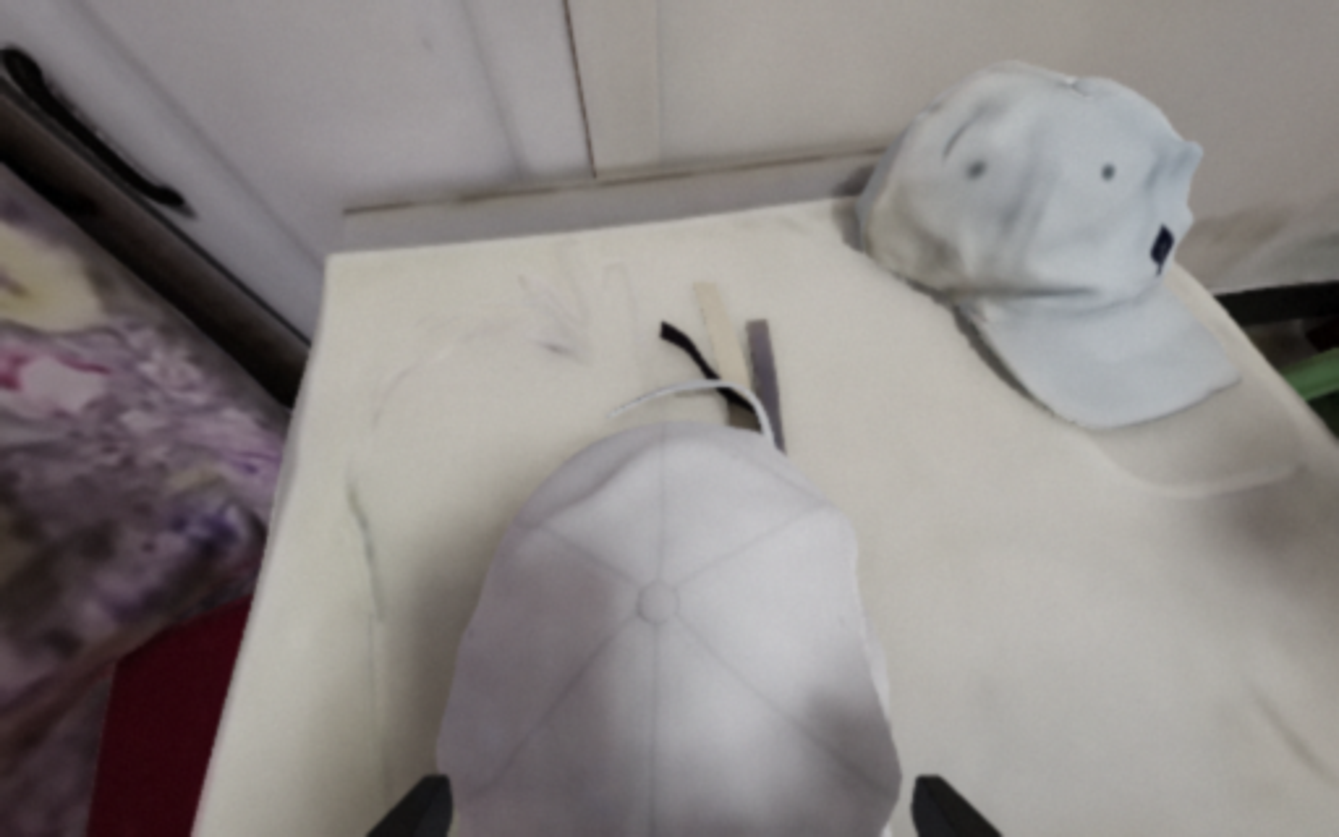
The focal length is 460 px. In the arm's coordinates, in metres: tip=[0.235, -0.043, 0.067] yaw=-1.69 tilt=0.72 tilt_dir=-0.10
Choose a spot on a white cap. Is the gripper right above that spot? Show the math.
White cap: pixel (636, 589)
Going straight down, the gripper lands at: (681, 765)
Error right in the picture ≈ -0.011 m
Error up in the picture ≈ 0.038 m
Picture right, in the arm's axes = (cos(yaw), sin(yaw)) = (cos(-1.69), sin(-1.69)) = (-0.119, -0.993)
Picture up, in the arm's axes = (-sin(yaw), cos(yaw)) = (0.993, -0.119)
Move = error right · picture right + error up · picture up = -0.011 · (-0.119, -0.993) + 0.038 · (0.993, -0.119) = (0.039, 0.006) m
Goal = tip + move = (0.235, -0.043) + (0.039, 0.006) = (0.274, -0.037) m
Distance to move = √(0.039² + 0.006²) = 0.039 m
Lined up (within 0.02 m)? 0.039 ≥ 0.02, so no
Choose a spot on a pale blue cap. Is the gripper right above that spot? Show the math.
Pale blue cap: pixel (1013, 158)
Going straight down, the gripper lands at: (681, 765)
Error right in the picture ≈ 0.203 m
Error up in the picture ≈ 0.289 m
Picture right, in the arm's axes = (cos(yaw), sin(yaw)) = (cos(-1.69), sin(-1.69)) = (-0.119, -0.993)
Picture up, in the arm's axes = (-sin(yaw), cos(yaw)) = (0.993, -0.119)
Move = error right · picture right + error up · picture up = 0.203 · (-0.119, -0.993) + 0.289 · (0.993, -0.119) = (0.263, -0.236) m
Goal = tip + move = (0.235, -0.043) + (0.263, -0.236) = (0.498, -0.279) m
Distance to move = √(0.263² + (-0.236)²) = 0.353 m
Lined up (within 0.02 m)? 0.353 ≥ 0.02, so no
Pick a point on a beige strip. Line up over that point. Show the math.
Beige strip: pixel (728, 349)
Going straight down, the gripper lands at: (681, 765)
Error right in the picture ≈ 0.039 m
Error up in the picture ≈ 0.224 m
Picture right, in the arm's axes = (cos(yaw), sin(yaw)) = (cos(-1.69), sin(-1.69)) = (-0.119, -0.993)
Picture up, in the arm's axes = (-sin(yaw), cos(yaw)) = (0.993, -0.119)
Move = error right · picture right + error up · picture up = 0.039 · (-0.119, -0.993) + 0.224 · (0.993, -0.119) = (0.218, -0.065) m
Goal = tip + move = (0.235, -0.043) + (0.218, -0.065) = (0.453, -0.108) m
Distance to move = √(0.218² + (-0.065)²) = 0.227 m
Lined up already (within 0.02 m)? 0.227 ≥ 0.02, so no
